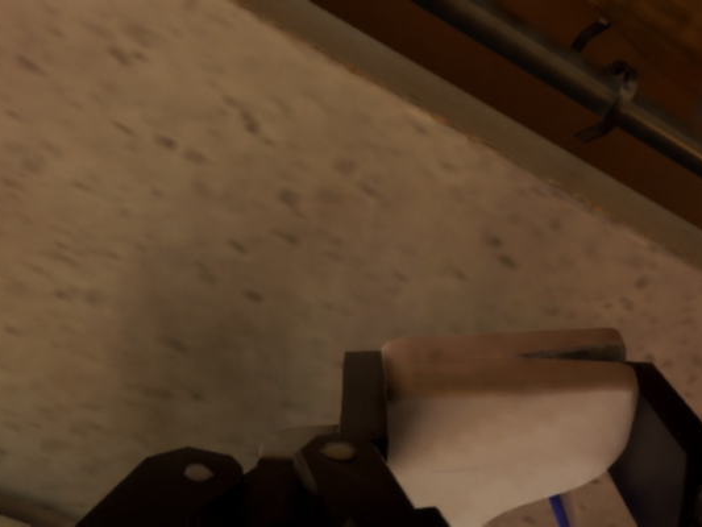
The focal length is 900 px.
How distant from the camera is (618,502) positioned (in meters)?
0.26

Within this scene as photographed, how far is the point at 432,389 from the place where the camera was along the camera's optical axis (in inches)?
6.00

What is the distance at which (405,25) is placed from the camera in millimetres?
347

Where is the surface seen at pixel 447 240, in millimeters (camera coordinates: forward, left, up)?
(215, -23, 6)

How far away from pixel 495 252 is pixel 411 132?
0.123 ft

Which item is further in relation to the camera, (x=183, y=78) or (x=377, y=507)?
(x=183, y=78)

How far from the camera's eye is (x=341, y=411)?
5.54 inches

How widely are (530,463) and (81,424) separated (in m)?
0.13

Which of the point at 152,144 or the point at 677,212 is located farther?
the point at 677,212

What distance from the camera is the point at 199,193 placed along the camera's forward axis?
0.688 feet

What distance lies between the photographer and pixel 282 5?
8.09 inches

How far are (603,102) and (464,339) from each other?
13.9 cm

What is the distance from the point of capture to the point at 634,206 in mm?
232

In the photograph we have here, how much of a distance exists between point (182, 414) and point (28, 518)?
0.182 feet

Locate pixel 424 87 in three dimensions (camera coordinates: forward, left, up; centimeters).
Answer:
(21.5, -1.8, 4.2)

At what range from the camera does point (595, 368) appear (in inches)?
6.07

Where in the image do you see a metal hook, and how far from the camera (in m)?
(627, 84), 0.272 m

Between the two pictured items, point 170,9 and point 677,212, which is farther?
point 677,212
